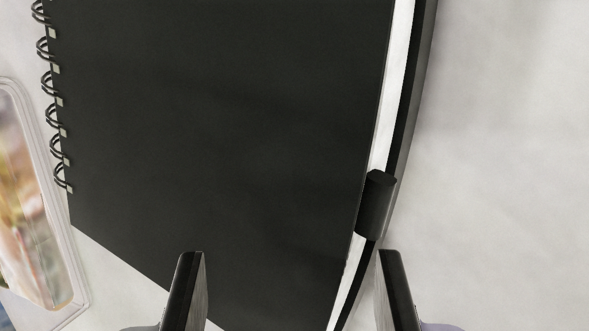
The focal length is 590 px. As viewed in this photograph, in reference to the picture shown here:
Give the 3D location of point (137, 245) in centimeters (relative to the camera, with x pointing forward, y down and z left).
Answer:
(23.7, 3.2, 6.3)

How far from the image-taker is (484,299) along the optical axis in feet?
0.579

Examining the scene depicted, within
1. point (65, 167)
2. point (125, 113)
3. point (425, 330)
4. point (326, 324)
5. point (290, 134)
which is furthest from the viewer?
point (65, 167)

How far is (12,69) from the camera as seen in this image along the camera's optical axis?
0.282m

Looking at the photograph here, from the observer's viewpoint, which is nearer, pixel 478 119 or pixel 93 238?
pixel 478 119

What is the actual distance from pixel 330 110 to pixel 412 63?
0.96 inches

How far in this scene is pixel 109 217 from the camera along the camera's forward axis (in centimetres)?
24.1

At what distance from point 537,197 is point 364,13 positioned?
0.222ft

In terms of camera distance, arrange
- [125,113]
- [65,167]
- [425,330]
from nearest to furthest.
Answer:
[425,330] < [125,113] < [65,167]

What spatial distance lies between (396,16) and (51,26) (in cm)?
13.5

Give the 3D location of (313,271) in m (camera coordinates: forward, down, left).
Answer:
(0.176, 0.032, -0.006)

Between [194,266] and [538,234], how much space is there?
0.093 m

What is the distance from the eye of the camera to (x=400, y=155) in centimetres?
16.5

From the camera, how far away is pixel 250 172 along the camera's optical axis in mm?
179

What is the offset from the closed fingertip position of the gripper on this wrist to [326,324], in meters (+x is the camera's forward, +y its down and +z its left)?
(0.010, 0.018, -0.011)

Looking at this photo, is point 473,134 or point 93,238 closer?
point 473,134

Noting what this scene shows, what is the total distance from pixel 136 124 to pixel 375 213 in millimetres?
94

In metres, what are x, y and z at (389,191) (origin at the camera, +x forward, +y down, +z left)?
(0.154, 0.007, -0.025)

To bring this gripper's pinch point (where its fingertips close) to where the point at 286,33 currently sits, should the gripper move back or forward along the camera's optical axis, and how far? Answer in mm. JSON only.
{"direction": "back", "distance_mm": 22}

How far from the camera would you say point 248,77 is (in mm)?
165

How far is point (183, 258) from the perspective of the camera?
16.0 centimetres

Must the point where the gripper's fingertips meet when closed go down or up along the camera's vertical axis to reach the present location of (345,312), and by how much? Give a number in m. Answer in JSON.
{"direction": "down", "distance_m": 0.020}

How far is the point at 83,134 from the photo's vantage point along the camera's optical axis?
0.746ft

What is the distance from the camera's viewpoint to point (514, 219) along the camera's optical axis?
0.526ft

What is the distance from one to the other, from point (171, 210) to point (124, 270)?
0.327 feet

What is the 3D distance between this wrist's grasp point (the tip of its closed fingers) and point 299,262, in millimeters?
8

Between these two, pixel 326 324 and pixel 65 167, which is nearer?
pixel 326 324
